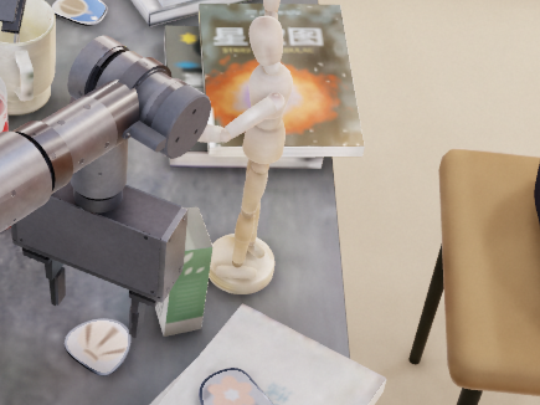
Of the small white fridge magnet @ (103, 338) and the surface at (101, 162), the lower depth value goes to the surface at (101, 162).
Between the grey orange flower disc @ (227, 390) and the surface at (152, 68), the lens is nearest to the surface at (152, 68).
In the depth comparison of the surface at (476, 395) and the surface at (44, 87), the closer one is the surface at (44, 87).
The distance between the lens and the surface at (135, 194) is 4.0 ft.
Of the surface at (106, 121) and the surface at (229, 5), the one with the larger depth is the surface at (229, 5).
The distance of the surface at (229, 5) from the grey orange flower disc @ (227, 390) is about 1.9 ft.
